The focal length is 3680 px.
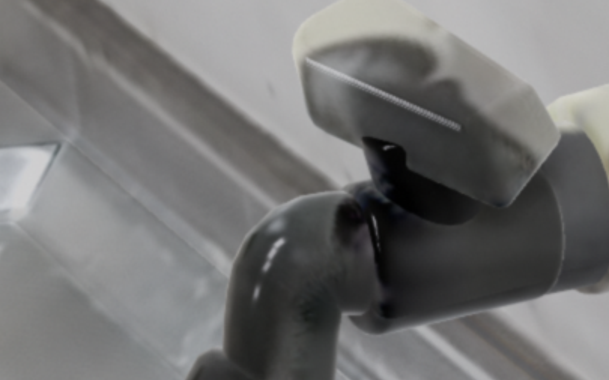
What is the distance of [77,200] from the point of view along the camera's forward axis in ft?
3.212

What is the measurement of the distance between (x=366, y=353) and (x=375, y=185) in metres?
0.306

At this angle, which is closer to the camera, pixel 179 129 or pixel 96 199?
pixel 179 129

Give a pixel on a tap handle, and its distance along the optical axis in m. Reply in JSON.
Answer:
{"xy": [378, 84], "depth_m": 0.542}

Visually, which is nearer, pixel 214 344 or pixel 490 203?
pixel 490 203

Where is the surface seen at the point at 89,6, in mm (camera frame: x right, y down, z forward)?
(-56, -48, 953)

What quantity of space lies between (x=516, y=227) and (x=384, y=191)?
0.021m

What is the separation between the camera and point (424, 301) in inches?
21.75

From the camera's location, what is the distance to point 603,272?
0.569 meters

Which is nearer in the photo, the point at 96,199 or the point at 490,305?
the point at 490,305

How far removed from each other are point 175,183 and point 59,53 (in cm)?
6.4

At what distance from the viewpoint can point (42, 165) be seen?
3.269ft

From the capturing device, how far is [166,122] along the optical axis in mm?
920

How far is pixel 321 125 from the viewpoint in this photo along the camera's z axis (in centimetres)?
55.5

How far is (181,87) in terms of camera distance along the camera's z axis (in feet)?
2.971

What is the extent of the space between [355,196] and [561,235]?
0.106 feet

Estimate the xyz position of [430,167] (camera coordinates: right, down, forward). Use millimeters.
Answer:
(19, -3, 541)

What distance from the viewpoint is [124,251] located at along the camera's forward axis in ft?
3.128
